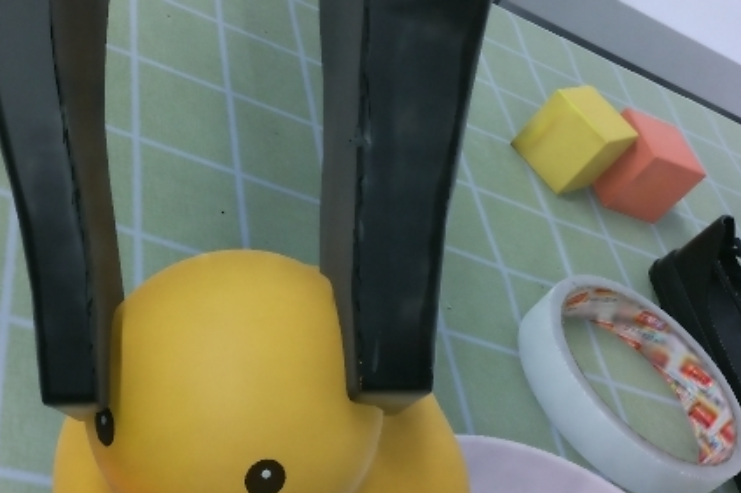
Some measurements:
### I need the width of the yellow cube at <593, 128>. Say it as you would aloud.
Forty-seven millimetres.

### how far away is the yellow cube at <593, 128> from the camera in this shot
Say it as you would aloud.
Four hundred fifty-seven millimetres.

